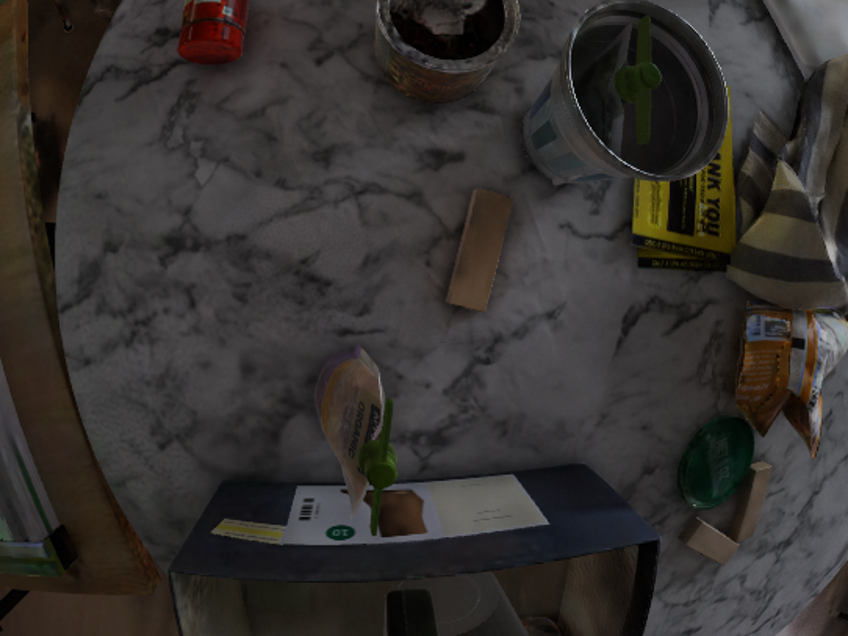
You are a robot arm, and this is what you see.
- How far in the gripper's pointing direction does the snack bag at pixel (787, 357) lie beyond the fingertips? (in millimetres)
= 161
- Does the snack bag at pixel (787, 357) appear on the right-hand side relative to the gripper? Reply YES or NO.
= YES.
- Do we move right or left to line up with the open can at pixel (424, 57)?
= right
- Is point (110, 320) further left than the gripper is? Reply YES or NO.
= YES.
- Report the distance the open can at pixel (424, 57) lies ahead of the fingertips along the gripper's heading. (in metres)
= 0.168
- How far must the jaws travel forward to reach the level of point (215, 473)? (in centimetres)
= 21.8
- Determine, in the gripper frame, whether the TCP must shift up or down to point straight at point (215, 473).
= down
